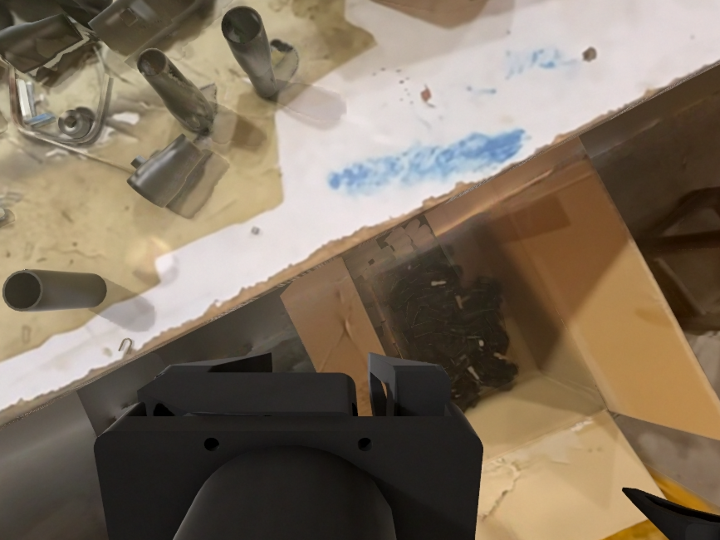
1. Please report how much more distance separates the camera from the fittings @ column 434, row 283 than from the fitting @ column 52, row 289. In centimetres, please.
47.9
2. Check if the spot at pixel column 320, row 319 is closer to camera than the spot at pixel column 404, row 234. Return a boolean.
True
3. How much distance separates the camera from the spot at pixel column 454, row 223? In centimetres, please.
67.5
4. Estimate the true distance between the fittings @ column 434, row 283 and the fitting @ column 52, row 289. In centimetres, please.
58.0
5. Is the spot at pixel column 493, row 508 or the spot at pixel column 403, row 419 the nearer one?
spot at pixel column 403, row 419
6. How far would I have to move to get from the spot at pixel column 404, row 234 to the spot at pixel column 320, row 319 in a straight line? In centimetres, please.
29.9
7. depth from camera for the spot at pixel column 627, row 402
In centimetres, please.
44.9
